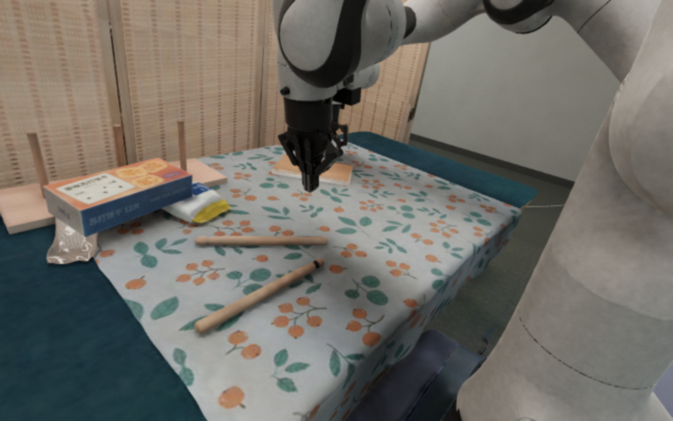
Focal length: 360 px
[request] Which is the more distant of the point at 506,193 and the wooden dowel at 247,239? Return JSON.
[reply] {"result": "point at 506,193"}
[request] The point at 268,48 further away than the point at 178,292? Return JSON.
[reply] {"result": true}
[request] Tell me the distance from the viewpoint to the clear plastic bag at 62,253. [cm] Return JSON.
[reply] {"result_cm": 53.6}
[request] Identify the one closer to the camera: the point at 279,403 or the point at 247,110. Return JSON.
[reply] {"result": "point at 279,403"}
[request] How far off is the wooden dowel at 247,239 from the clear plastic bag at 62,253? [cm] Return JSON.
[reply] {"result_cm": 27.1}
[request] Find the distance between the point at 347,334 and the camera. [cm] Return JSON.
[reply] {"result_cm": 48.7}
